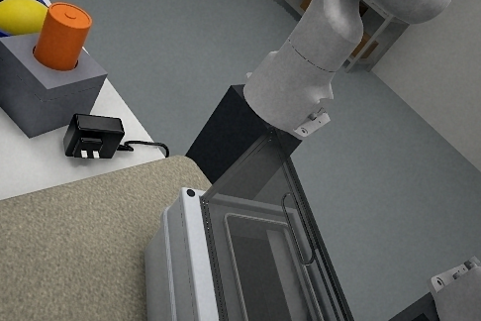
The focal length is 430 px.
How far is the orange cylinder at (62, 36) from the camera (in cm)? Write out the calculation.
Real size ≈ 7.9 cm
Edge pixels: (52, 69), (73, 5)
Size in the image = √((73 − 52)² + (69 − 5)²) = 67 px
Distance from the camera = focal length × real size / size in the image = 430 × 7.9 / 67 = 50.7 cm
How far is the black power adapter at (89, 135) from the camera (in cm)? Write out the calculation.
Real size ≈ 7.1 cm
Edge pixels: (64, 135), (124, 135)
Size in the image = 124 − 64 = 60 px
Distance from the camera = focal length × real size / size in the image = 430 × 7.1 / 60 = 50.9 cm
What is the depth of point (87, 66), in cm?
53.7
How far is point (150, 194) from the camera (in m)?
0.480
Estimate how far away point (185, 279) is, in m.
0.324
